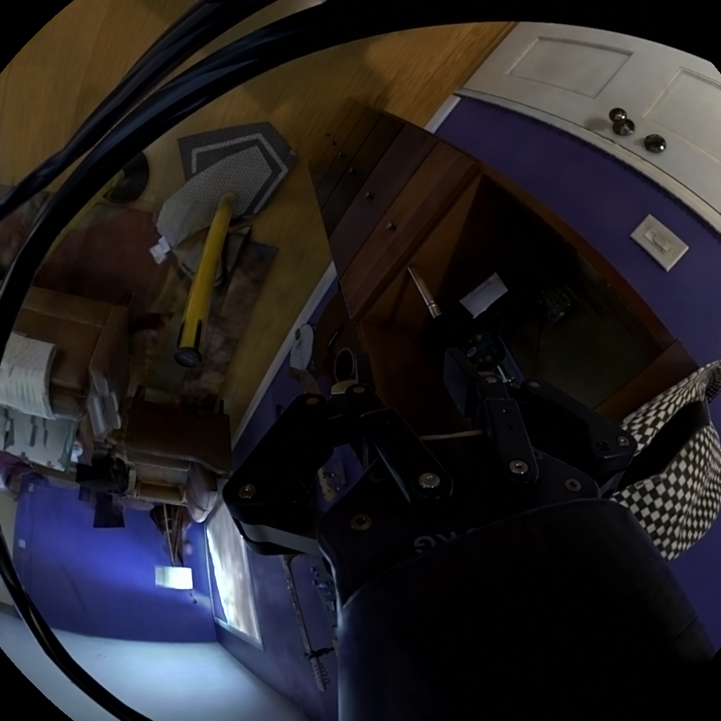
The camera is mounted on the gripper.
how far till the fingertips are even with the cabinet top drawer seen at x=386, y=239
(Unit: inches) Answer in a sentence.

The forward distance from the fingertips along the gripper's pointing direction to the cabinet top drawer seen at x=386, y=239 is 16.4 in.

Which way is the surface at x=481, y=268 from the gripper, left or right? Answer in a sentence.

Aligning the TCP with the surface at x=481, y=268 requires a shift to the right.

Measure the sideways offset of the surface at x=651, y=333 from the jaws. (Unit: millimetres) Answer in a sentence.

The left-right offset of the surface at x=651, y=333 with respect to the end effector is 221 mm right.

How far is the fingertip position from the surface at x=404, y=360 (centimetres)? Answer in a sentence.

Measured from the fingertips, the surface at x=404, y=360 is 41.5 cm away.

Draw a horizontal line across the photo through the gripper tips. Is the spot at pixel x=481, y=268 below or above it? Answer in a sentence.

The spot at pixel x=481, y=268 appears above the gripper tips in the photo.

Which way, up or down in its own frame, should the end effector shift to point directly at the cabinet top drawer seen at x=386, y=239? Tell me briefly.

It's up.

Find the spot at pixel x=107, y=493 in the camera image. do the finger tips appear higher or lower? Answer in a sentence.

In the camera image, the finger tips appear higher than the spot at pixel x=107, y=493.

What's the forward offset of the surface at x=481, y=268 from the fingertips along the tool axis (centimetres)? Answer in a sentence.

The axial distance from the jaws to the surface at x=481, y=268 is 39.1 cm.

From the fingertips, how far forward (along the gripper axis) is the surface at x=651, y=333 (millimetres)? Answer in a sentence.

The fingertips would come level with the surface at x=651, y=333 after a forward move of 14 mm.

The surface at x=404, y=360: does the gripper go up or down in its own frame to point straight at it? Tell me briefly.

Move the gripper down.

